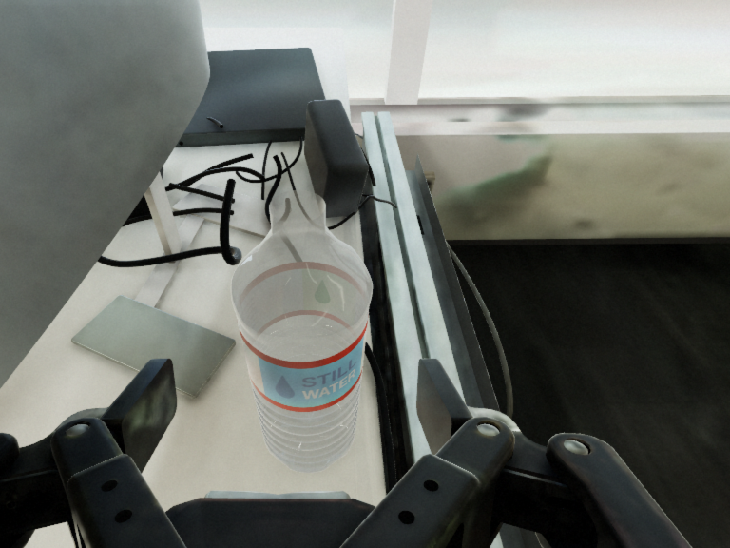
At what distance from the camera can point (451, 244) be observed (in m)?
1.637

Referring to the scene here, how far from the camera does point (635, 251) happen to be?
1670 millimetres

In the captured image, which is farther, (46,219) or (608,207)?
(608,207)

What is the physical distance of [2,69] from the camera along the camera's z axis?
0.175 meters

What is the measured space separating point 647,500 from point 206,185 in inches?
20.13

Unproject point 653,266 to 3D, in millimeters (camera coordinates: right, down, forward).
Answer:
(1013, -25, 1613)

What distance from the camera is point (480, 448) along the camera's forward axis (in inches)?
3.90

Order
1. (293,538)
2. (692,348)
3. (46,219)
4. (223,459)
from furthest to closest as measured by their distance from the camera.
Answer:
(692,348) → (223,459) → (46,219) → (293,538)

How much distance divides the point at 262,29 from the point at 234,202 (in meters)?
0.742

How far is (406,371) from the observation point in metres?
0.494

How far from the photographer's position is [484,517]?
0.310 ft

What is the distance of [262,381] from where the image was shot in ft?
0.671

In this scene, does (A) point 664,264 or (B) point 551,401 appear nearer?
(B) point 551,401

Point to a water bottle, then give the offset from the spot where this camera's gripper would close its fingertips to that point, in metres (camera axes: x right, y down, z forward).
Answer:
(319, 302), offset (0.007, -0.023, 0.011)

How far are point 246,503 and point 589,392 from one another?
4.340 feet

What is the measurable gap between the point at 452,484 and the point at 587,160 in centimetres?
160.7

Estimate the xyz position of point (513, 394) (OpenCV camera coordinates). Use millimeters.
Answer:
(395, 326, 1190)

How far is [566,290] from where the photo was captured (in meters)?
1.495
